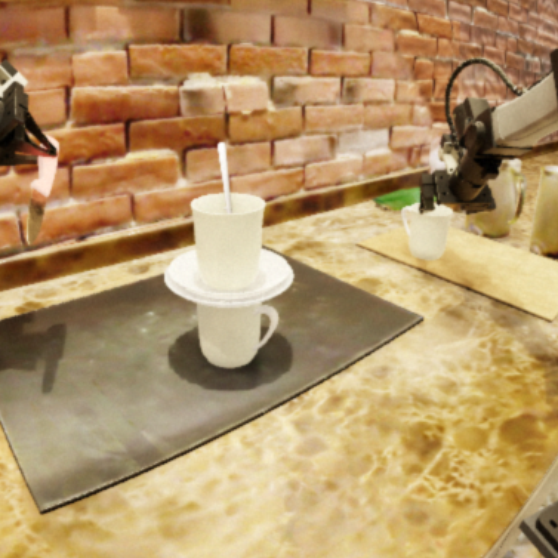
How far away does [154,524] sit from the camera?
40.3cm

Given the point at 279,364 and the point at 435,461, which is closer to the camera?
the point at 435,461

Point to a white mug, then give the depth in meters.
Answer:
(428, 227), 0.928 meters

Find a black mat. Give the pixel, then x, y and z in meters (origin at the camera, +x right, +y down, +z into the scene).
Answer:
(68, 435), at (-0.224, 0.177, 0.486)

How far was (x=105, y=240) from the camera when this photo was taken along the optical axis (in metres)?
0.885

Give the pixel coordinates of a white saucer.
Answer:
[187, 271]

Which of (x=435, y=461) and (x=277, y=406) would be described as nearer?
(x=435, y=461)

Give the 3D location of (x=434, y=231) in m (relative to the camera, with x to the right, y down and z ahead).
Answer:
(0.305, -0.087, 0.930)

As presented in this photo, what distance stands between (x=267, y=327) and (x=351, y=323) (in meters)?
0.128

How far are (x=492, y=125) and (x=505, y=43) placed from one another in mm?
1481

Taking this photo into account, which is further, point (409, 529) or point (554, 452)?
point (554, 452)

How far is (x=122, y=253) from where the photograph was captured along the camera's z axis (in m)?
0.917

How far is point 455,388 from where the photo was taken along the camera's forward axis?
59.9 centimetres

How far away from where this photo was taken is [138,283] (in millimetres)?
834

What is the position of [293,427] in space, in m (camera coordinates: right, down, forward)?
(0.018, 0.167, 0.538)

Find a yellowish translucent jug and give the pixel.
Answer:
(549, 224)

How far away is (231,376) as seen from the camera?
2.000ft

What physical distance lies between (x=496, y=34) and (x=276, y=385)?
1.738 metres

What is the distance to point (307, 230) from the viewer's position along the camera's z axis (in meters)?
1.127

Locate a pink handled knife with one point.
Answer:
[42, 188]

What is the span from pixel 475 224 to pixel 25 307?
3.188 ft

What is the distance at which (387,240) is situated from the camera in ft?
3.482
